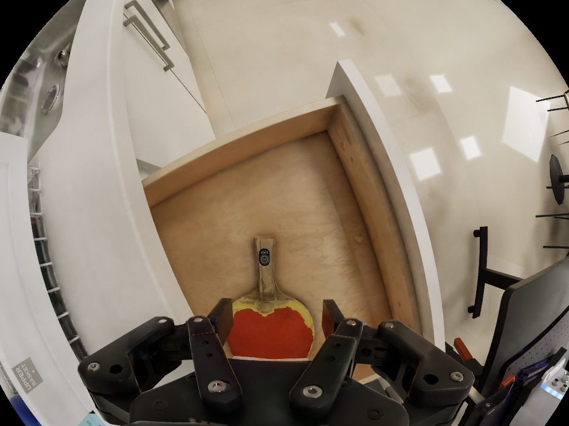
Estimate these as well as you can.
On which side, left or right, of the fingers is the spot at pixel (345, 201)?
Pretty sure it's right.
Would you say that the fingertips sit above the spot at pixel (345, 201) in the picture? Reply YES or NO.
NO.
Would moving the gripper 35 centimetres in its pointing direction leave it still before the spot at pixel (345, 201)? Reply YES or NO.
NO
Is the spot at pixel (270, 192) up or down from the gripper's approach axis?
It's up in the gripper's frame.
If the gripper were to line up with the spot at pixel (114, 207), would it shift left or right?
Looks like left.
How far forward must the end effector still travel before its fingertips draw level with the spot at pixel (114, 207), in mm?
Something like 29 millimetres.
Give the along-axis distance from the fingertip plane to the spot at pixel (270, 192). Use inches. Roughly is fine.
Roughly 7 inches.
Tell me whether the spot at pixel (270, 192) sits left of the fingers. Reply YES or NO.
YES
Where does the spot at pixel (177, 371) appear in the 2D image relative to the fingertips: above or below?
The spot at pixel (177, 371) appears below the fingertips in the 2D image.
